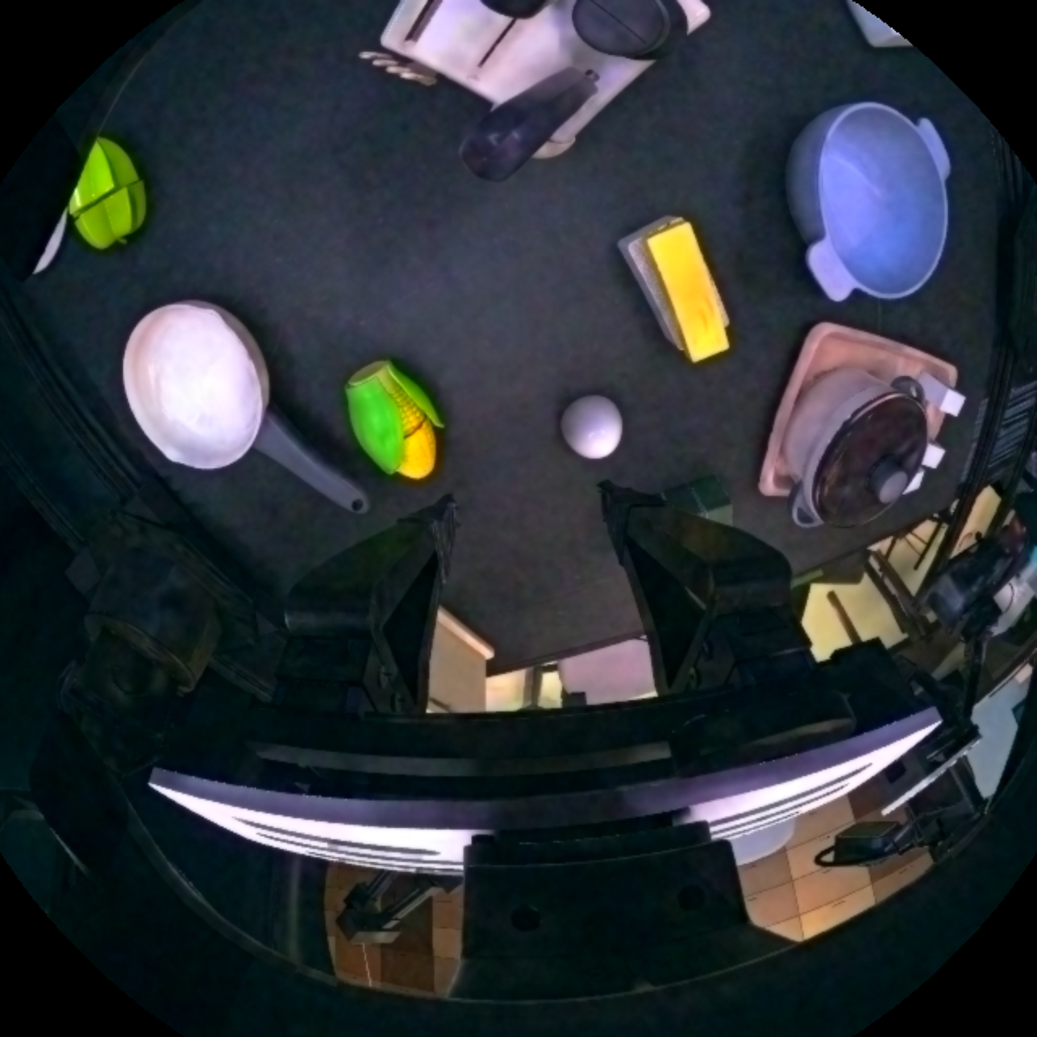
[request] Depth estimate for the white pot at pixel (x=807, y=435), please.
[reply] Close to 239 millimeters.
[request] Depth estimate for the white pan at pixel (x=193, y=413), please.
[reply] Close to 237 millimeters.
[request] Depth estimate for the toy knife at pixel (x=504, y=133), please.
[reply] Close to 55 millimeters.
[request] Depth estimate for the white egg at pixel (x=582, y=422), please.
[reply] Close to 250 millimeters.
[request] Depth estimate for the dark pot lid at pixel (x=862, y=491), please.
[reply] Close to 232 millimeters.
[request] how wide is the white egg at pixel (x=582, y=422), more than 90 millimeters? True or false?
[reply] false
